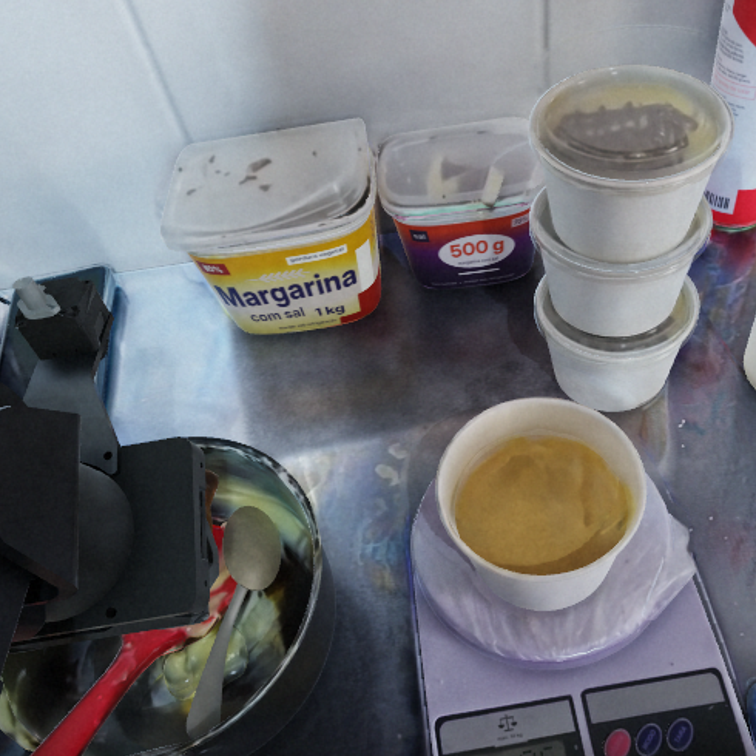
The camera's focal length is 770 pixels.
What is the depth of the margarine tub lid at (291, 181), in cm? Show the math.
True size ≈ 14.6 cm
Edges: (165, 202), (371, 169)
Apparent size = √((371 − 165)² + (202 − 169)²) = 209 px
Distance from the camera = focal length × true size ÷ apparent size = 770 × 14.6 ÷ 209 = 53.8 cm
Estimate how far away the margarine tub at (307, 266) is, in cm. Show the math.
True size ≈ 13.0 cm
Edges: (228, 311), (376, 227)
Apparent size = √((376 − 228)² + (311 − 227)²) = 170 px
Distance from the camera = focal length × true size ÷ apparent size = 770 × 13.0 ÷ 170 = 58.9 cm
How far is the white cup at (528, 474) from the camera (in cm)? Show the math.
True size ≈ 10.2 cm
Edges: (481, 412), (605, 575)
Apparent size = √((605 − 481)² + (575 − 412)²) = 205 px
Distance from the camera = focal length × true size ÷ apparent size = 770 × 10.2 ÷ 205 = 38.3 cm
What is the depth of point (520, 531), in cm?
39.5
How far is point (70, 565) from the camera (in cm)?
22.0
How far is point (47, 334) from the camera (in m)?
0.302
